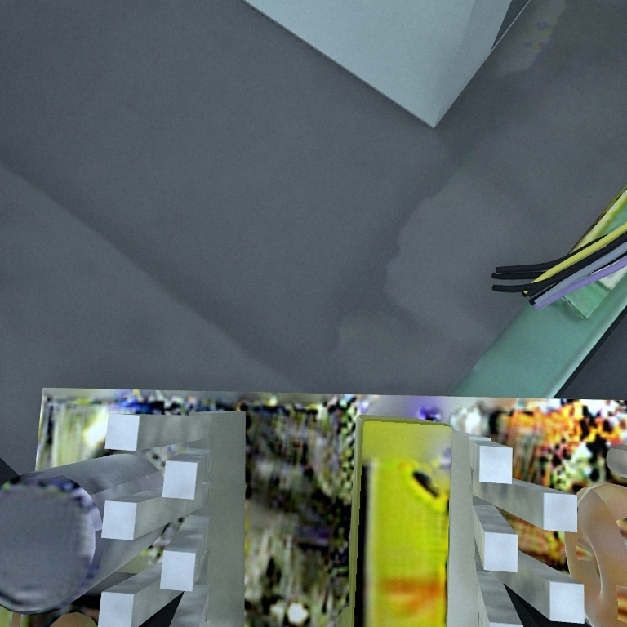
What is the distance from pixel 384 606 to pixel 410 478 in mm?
18

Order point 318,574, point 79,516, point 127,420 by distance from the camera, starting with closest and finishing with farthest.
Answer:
point 127,420, point 79,516, point 318,574

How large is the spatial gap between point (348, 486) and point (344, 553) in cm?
1.4

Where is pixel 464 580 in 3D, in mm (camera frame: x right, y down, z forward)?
(26, 46, 102)

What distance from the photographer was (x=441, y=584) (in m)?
0.084

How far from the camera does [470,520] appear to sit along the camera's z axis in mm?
96

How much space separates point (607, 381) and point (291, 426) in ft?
0.369

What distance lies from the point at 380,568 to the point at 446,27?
6.82 inches

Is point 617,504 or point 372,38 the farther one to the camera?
point 372,38

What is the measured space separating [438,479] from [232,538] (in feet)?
0.153

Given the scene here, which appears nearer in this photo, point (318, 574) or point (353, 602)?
point (353, 602)

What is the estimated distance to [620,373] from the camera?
18.7 cm

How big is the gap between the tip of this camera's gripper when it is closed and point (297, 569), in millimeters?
26

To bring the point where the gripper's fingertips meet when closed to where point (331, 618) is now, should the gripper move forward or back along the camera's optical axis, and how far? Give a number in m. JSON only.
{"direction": "forward", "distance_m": 0.022}

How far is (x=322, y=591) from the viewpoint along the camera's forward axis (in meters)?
0.125

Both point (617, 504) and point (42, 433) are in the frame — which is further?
point (42, 433)

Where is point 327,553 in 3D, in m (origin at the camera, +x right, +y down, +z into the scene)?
(0.003, 0.051, 0.126)

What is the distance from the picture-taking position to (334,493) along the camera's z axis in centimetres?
12.8

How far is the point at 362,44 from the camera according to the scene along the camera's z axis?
19.6 cm

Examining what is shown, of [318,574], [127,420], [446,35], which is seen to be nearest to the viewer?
[127,420]

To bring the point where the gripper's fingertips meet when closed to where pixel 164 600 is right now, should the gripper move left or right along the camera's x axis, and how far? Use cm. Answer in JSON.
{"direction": "left", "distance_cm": 2.4}

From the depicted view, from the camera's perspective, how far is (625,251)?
0.138 m

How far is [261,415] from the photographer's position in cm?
13.1

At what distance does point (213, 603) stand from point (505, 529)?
50mm

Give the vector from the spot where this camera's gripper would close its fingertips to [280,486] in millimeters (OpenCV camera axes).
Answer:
(-12, -10, 26)

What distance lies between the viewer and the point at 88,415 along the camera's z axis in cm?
13.3

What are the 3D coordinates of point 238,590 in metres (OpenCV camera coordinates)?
(-0.015, 0.055, 0.119)
